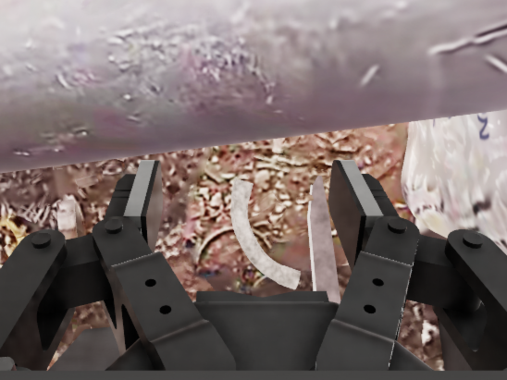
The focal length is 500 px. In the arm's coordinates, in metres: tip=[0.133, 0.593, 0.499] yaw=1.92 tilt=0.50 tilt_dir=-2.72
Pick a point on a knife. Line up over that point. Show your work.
Knife: pixel (322, 239)
Where the gripper would land: (240, 165)
Gap right in the picture ~ 0.098 m
Gap up in the picture ~ -0.089 m
Picture right, in the arm's axes = (cos(yaw), sin(yaw)) = (cos(1.92), sin(1.92)) = (-0.342, 0.940)
Picture up, in the arm's axes = (-sin(yaw), cos(yaw)) = (-0.940, -0.342)
Move = gap right * picture right + gap up * picture up = 0.098 * (-0.342, 0.940) + (-0.089) * (-0.940, -0.342) = (0.050, 0.123) m
Goal = tip + move = (0.133, 0.593) + (0.050, 0.123) = (0.183, 0.716) m
Distance to move = sqrt(0.050**2 + 0.123**2) = 0.133 m
Lined up to begin with (within 0.02 m)? 0.133 >= 0.02, so no
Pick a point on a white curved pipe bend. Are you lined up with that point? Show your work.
White curved pipe bend: pixel (247, 242)
Where the gripper would land: (240, 165)
Gap right in the picture ~ 0.008 m
Gap up in the picture ~ -0.090 m
Picture right, in the arm's axes = (cos(yaw), sin(yaw)) = (cos(1.92), sin(1.92)) = (-0.342, 0.940)
Picture up, in the arm's axes = (-sin(yaw), cos(yaw)) = (-0.940, -0.342)
Move = gap right * picture right + gap up * picture up = 0.008 * (-0.342, 0.940) + (-0.090) * (-0.940, -0.342) = (0.082, 0.038) m
Goal = tip + move = (0.133, 0.593) + (0.082, 0.038) = (0.215, 0.631) m
Distance to move = sqrt(0.082**2 + 0.038**2) = 0.090 m
Lined up (within 0.02 m)? 0.090 >= 0.02, so no
